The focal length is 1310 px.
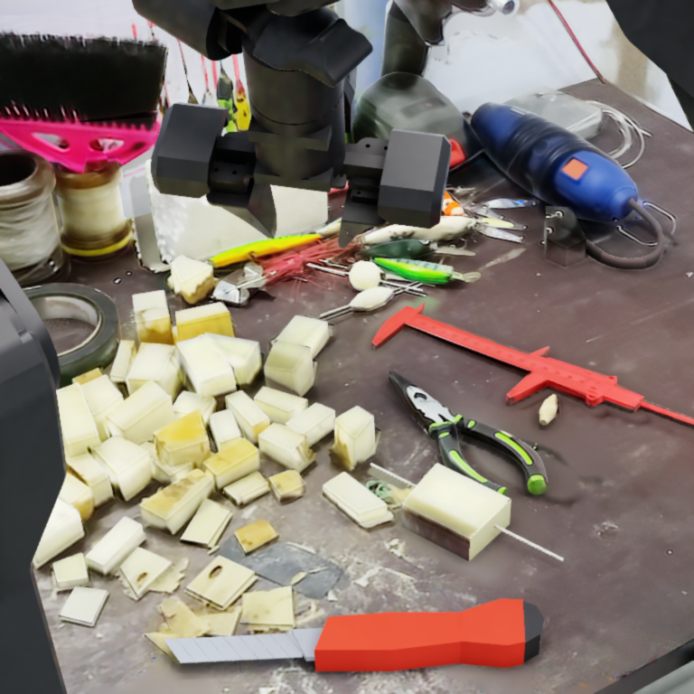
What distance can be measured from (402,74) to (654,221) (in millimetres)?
267

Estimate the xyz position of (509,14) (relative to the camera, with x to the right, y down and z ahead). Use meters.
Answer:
(0.127, -0.261, 1.031)

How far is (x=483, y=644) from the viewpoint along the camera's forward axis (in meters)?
0.74

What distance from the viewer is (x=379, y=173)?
83.2cm

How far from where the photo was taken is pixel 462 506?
827 mm

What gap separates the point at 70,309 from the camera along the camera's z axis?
3.416 ft

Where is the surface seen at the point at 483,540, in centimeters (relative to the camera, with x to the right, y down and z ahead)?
(8.6, 12.1, 82.2)

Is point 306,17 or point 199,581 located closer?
point 306,17

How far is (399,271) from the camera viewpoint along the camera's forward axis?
1076 mm

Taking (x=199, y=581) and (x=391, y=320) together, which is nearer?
(x=199, y=581)

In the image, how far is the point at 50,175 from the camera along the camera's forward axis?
1.04 metres

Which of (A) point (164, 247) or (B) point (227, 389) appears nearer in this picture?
(B) point (227, 389)

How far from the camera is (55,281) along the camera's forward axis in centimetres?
107.4

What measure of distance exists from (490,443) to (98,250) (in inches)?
15.70

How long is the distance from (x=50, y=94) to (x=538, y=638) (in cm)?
57.0

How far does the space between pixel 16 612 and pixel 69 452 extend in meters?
0.50

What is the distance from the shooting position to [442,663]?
29.48 inches
